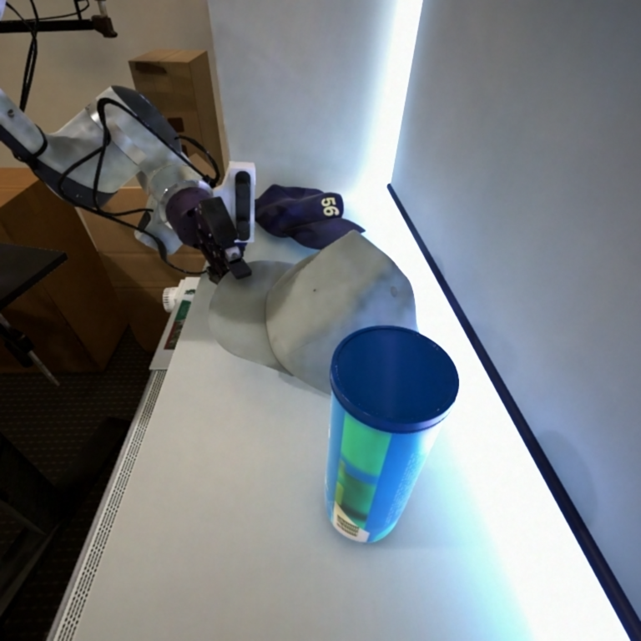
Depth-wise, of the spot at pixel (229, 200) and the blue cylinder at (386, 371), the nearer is the blue cylinder at (386, 371).
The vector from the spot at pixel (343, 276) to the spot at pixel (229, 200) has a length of 28.8 cm.
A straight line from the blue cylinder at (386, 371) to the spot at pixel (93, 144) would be 49.7 cm long.
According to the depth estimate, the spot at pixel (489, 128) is 44.5 cm from the camera.
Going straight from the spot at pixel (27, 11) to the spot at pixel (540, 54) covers 180.0 cm.
